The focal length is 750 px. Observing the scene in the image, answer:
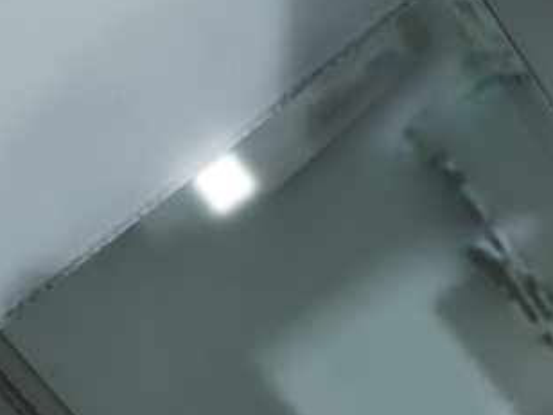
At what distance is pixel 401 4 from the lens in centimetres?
7.2

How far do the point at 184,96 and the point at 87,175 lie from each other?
0.042ft

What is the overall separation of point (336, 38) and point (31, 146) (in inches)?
1.28

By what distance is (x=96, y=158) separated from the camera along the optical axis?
78 millimetres

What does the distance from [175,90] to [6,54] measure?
0.02 m

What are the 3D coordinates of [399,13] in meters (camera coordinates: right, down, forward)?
(0.012, -0.019, 0.072)

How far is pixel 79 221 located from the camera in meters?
0.08

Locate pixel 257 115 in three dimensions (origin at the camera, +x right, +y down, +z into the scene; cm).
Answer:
(-0.2, -0.9, 7.6)

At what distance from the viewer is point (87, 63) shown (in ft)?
0.25

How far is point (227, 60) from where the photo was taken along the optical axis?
0.245ft

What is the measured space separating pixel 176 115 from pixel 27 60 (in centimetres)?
1.5

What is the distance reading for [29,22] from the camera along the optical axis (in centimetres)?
7.5

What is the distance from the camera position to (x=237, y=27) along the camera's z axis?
0.07 meters

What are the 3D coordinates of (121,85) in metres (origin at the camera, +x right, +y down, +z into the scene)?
(-0.015, -0.012, 0.076)

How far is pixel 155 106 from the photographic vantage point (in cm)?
7.6

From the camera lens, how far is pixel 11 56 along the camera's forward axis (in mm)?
76

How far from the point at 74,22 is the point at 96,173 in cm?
1.5
